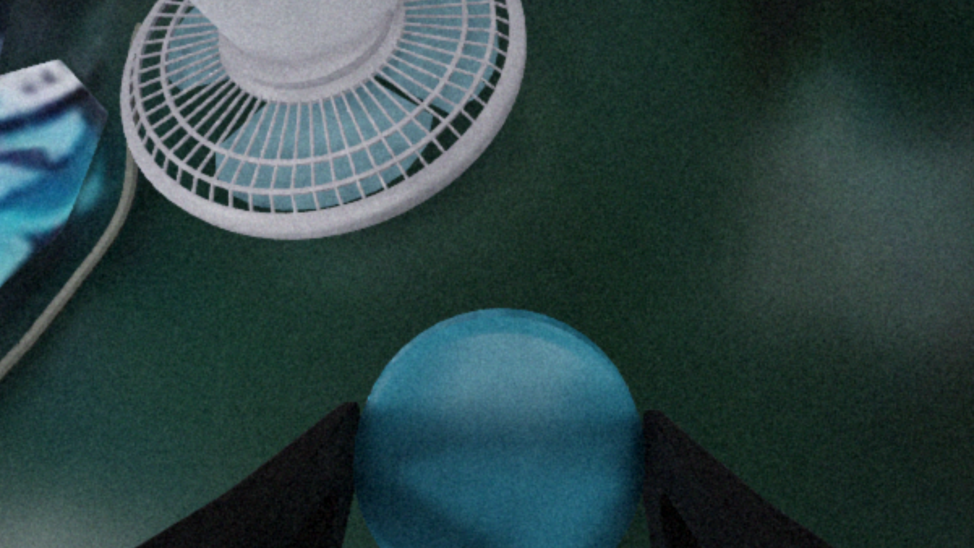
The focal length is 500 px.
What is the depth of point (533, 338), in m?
0.097
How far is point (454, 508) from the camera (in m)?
0.097
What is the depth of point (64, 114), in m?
0.301
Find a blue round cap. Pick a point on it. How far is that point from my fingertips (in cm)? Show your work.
Where the fingertips would meet: at (501, 430), depth ~ 10.3 cm
Blue round cap: at (475, 487), depth ~ 9.7 cm
Ahead = object depth - fingertip depth = 9.7 - 10.3 = -0.6 cm
Right of the fingertips ~ -0.5 cm
Down from the fingertips ~ 0.8 cm
Total distance = sqrt(ahead**2 + right**2 + down**2) = sqrt((-0.6)**2 + (-0.5)**2 + 0.8**2) = 1.1 cm
